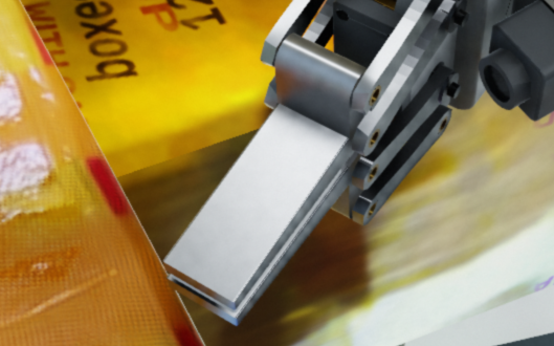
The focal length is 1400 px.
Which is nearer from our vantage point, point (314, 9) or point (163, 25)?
point (314, 9)

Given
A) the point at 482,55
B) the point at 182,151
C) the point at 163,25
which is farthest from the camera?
the point at 163,25

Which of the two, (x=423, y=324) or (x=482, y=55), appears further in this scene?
(x=423, y=324)

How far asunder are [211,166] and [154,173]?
0.103 feet

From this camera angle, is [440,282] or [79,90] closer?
[79,90]

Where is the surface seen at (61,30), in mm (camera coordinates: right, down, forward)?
(-117, -77, 761)

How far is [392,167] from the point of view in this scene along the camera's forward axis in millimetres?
429

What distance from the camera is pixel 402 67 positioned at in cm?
39.4

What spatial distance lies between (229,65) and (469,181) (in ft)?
0.602

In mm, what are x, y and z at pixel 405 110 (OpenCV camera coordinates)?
(38, -18, 418)

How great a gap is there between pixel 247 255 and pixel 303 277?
1.556 ft

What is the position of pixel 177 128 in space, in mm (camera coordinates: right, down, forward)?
(-51, -23, 719)

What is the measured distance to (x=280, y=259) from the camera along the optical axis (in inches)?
15.16

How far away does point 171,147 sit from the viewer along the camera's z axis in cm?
71.3

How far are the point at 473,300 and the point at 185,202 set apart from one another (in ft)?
0.985

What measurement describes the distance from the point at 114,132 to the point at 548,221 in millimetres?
339

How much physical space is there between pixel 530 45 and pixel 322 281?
1.542 feet

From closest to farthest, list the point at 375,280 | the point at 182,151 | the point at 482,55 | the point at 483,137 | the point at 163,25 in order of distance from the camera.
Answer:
the point at 482,55 < the point at 182,151 < the point at 163,25 < the point at 483,137 < the point at 375,280

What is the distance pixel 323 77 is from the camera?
1.227 feet

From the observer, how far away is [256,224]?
37.8 cm

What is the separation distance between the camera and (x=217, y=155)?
72.2 cm

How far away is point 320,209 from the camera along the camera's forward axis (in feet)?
1.297

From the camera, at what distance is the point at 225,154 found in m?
0.724
